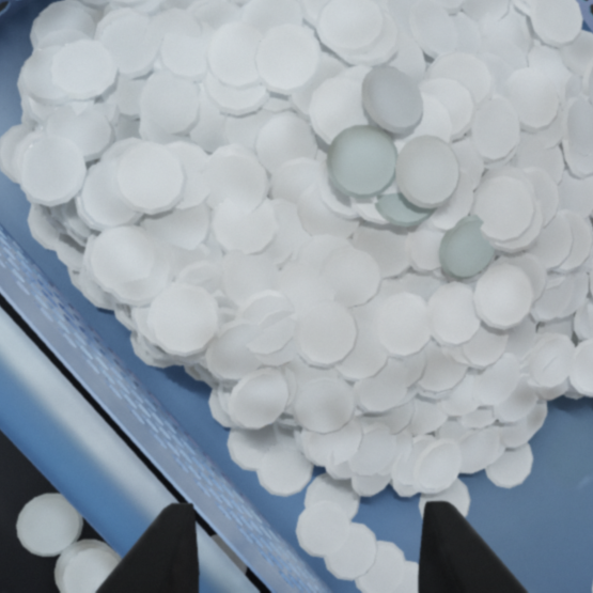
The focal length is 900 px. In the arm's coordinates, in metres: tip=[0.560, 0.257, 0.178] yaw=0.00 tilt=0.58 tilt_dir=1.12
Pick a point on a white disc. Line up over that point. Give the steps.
White disc: pixel (314, 342)
Spot straight below the gripper: (169, 404)
Offset right in the image ≈ 0.028 m
Offset up in the image ≈ 0.018 m
Image right, in the arm's axes = (cos(yaw), sin(yaw)) = (cos(0.00), sin(0.00)) = (1.000, 0.000)
Image up, in the arm's axes = (-sin(yaw), cos(yaw)) = (0.000, 1.000)
Move = offset right × image right + offset up × image up = 0.028 × (1.000, 0.000) + 0.018 × (0.000, 1.000) = (0.028, 0.018) m
New position = tip + move = (0.560, 0.257) + (0.028, 0.018) = (0.588, 0.275) m
Distance to move = √(0.028² + 0.018²) = 0.033 m
Lined up to begin with (within 0.02 m)? 0.033 ≥ 0.02, so no
